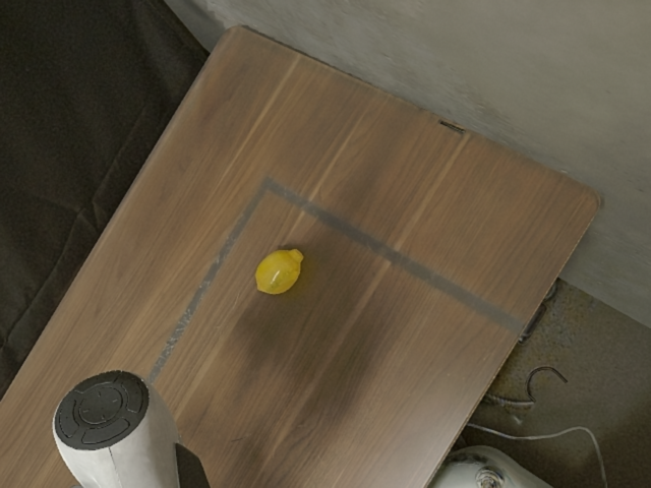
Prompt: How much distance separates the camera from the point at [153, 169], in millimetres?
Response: 1084mm.

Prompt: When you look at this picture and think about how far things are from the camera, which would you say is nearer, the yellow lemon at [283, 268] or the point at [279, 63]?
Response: The yellow lemon at [283, 268].

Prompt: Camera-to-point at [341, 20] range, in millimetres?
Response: 780mm.

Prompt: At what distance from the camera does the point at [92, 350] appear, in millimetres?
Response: 1049mm.

